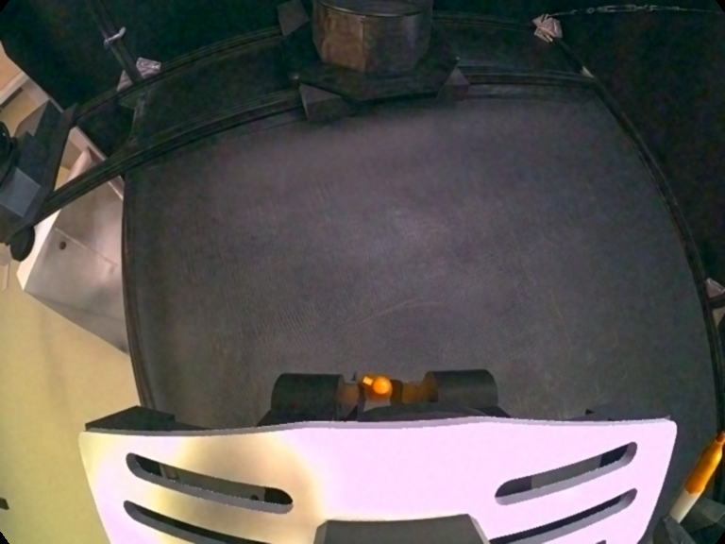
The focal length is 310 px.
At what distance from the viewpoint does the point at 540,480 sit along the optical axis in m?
0.213

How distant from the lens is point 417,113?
0.316 metres

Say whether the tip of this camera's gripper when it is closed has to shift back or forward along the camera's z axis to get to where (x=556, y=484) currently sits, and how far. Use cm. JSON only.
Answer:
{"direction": "back", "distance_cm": 11.4}

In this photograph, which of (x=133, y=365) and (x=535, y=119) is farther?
(x=535, y=119)

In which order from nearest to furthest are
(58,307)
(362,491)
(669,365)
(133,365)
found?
(362,491)
(133,365)
(669,365)
(58,307)

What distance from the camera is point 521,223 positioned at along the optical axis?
285mm

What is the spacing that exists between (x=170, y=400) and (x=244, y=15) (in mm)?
496

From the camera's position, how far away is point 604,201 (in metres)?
0.305

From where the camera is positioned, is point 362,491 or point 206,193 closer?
point 362,491

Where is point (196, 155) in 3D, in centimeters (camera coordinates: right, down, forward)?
(-18.3, -12.9, 28.9)

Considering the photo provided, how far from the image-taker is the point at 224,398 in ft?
0.738

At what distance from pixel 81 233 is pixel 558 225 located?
0.973m

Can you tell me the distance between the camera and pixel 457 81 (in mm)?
286

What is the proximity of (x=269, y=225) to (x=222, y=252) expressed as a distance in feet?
0.166

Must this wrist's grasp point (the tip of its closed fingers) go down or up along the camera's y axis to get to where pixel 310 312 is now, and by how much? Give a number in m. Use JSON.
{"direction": "up", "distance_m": 0.031}

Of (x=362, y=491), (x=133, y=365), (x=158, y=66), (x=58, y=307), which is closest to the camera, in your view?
(x=362, y=491)

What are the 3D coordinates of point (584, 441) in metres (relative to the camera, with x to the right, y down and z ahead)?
(0.043, 0.033, 0.042)

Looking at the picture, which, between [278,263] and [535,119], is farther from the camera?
[535,119]

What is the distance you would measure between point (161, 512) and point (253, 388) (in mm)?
198

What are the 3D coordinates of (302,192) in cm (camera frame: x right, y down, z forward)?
(-5.7, -7.5, 28.0)

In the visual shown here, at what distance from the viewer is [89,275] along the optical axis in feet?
2.031

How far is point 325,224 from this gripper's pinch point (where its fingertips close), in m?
0.162

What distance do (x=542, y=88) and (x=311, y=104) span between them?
1.191 feet

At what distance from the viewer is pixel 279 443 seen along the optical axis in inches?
1.72

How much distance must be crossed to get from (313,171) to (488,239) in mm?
182

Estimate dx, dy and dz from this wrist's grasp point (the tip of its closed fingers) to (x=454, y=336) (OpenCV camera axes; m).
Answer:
(0.070, -0.009, 0.093)

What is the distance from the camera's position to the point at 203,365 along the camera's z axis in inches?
9.10
